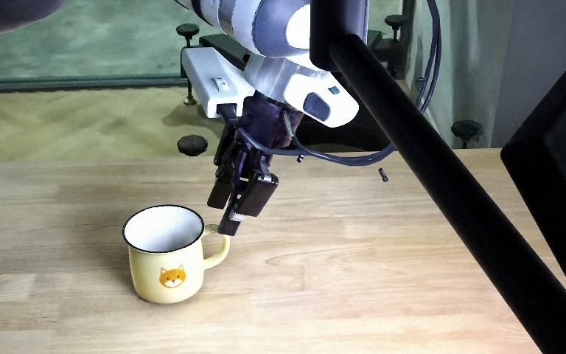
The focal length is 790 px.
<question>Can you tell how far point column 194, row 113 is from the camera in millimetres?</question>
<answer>2804</answer>
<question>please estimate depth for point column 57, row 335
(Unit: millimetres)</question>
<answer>907</answer>
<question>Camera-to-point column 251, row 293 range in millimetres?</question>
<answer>967</answer>
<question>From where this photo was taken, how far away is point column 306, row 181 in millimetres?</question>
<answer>1178</answer>
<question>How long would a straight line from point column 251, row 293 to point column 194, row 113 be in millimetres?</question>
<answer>1894</answer>
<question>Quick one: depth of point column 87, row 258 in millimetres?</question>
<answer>1024</answer>
